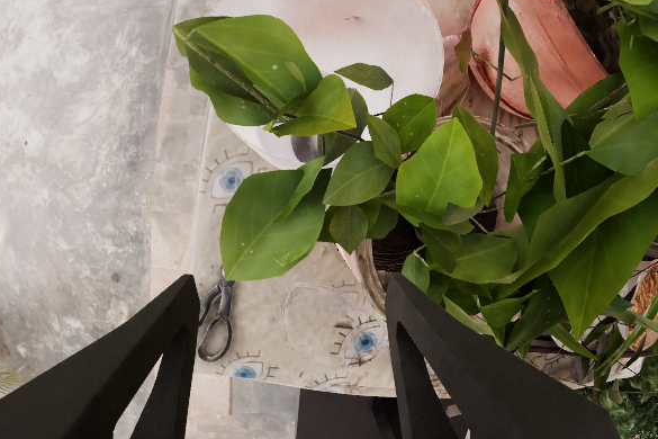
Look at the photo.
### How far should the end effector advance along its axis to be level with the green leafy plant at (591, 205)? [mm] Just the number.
22

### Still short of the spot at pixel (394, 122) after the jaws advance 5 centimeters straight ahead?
yes

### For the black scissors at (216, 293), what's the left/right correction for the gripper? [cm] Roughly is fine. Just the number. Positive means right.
-9

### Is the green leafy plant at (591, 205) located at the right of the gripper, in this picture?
yes

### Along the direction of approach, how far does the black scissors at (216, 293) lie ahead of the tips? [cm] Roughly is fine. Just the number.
23

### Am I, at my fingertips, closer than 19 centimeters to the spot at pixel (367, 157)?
yes

